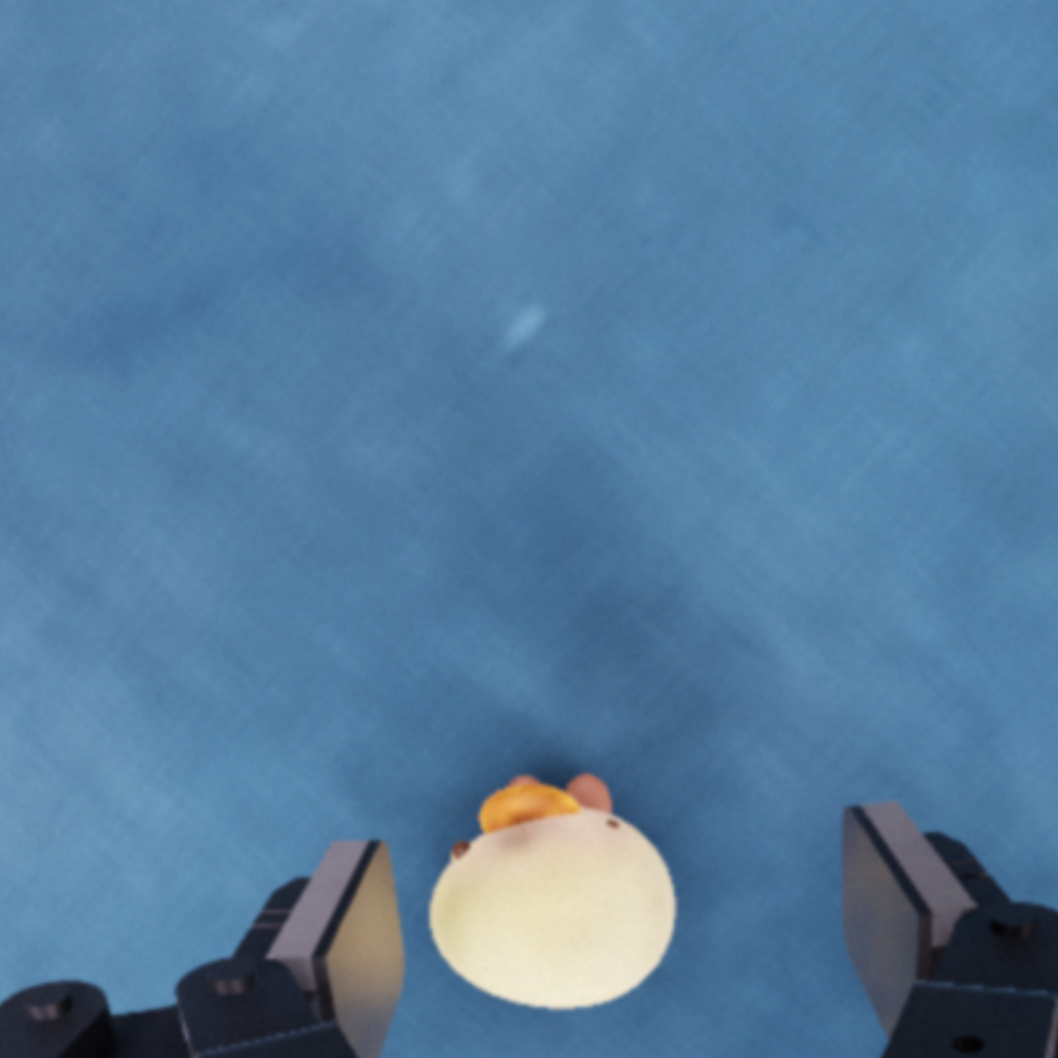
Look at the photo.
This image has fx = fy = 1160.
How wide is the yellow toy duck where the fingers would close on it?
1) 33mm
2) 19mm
1)
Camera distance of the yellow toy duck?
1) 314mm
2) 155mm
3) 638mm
2)
